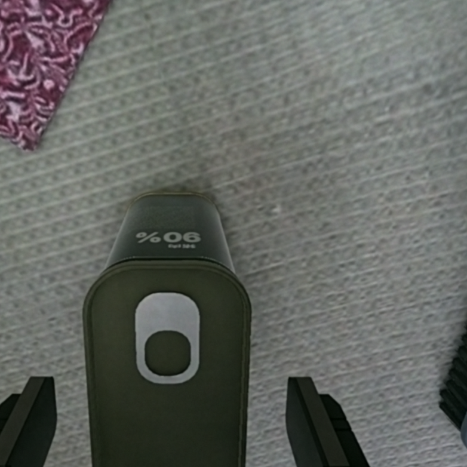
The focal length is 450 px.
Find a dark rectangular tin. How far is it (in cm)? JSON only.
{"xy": [200, 318], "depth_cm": 13.9}
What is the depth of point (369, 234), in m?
0.226
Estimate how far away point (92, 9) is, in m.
0.197
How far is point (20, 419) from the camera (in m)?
0.128
